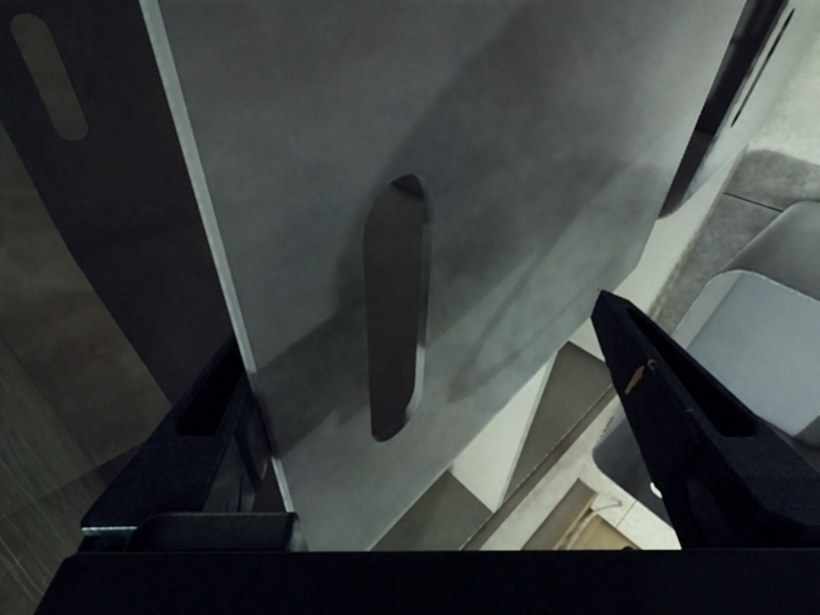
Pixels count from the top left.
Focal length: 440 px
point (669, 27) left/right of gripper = right
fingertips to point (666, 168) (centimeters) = 20
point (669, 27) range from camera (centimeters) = 16
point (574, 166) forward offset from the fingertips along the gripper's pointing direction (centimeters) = 5
